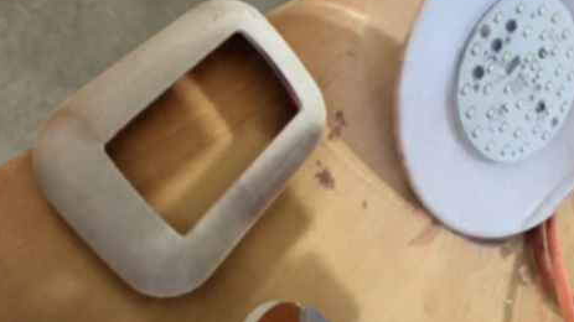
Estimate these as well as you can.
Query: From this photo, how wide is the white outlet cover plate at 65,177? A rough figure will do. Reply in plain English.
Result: The real-world width of the white outlet cover plate at 65,177 is close to 6 cm.
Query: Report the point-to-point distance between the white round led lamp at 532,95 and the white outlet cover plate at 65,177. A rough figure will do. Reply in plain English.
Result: The vector from the white round led lamp at 532,95 to the white outlet cover plate at 65,177 has a length of 21 cm.
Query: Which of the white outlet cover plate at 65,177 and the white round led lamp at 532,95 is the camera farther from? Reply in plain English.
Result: Ranking the white outlet cover plate at 65,177 and the white round led lamp at 532,95 by depth, the farther comes out as the white round led lamp.
